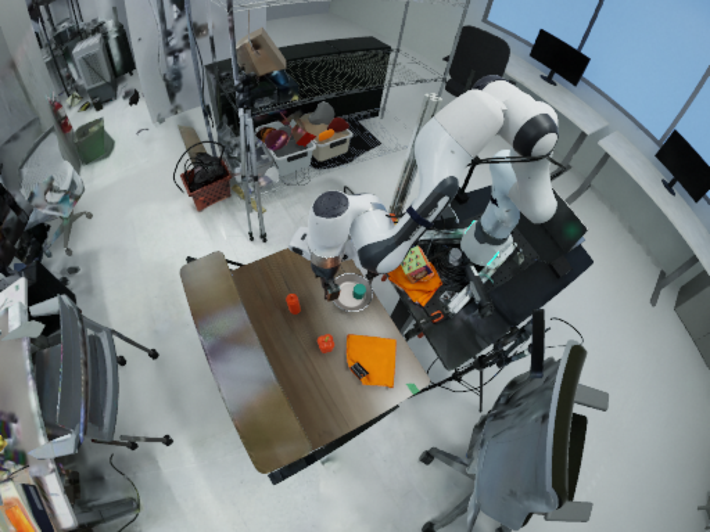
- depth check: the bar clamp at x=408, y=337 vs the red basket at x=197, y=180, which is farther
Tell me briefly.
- Looks like the red basket.
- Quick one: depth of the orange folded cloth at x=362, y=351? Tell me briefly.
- It's 91.4 cm away.
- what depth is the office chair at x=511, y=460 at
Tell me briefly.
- Maybe 74.7 cm.
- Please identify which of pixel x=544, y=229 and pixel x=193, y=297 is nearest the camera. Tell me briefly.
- Going with pixel x=193, y=297.
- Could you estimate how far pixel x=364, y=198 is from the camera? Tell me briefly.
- 65.4 cm.
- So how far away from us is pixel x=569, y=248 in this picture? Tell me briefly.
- I'd say 120.5 cm.
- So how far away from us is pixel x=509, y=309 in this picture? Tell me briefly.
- Close to 105.9 cm.
